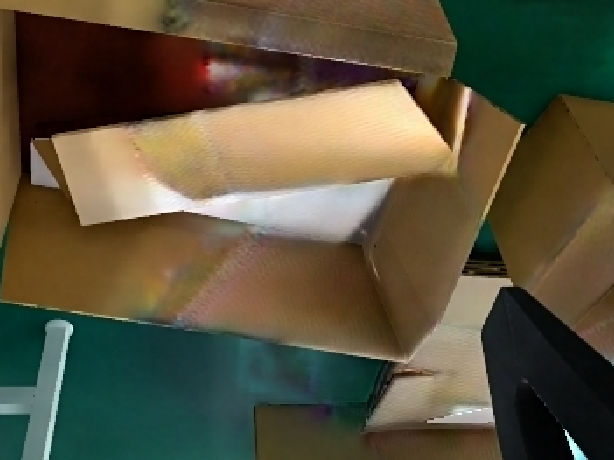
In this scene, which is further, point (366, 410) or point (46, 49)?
point (366, 410)

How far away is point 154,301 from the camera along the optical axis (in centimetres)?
80.6

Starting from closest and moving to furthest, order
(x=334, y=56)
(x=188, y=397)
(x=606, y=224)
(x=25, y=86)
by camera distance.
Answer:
(x=334, y=56) < (x=25, y=86) < (x=606, y=224) < (x=188, y=397)

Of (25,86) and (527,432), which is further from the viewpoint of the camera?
(25,86)

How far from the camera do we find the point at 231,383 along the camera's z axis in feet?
5.40

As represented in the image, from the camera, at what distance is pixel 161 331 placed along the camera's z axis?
57.91 inches

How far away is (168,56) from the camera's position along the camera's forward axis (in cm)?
76.3

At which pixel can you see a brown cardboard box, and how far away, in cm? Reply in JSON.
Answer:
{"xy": [167, 128], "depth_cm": 62.6}

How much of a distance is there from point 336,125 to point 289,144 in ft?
0.17

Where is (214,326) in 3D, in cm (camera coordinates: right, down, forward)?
(-11.2, 11.3, 81.5)

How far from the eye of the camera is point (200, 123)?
62.1 centimetres

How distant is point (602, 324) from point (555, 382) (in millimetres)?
1072

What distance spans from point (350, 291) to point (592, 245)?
0.33 metres

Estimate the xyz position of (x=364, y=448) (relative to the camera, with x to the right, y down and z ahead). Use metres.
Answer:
(0.124, 0.504, 1.669)

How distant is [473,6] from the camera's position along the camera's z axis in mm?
983

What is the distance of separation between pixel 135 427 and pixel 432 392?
748 millimetres

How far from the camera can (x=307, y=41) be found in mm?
684

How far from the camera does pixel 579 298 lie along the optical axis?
0.99 metres
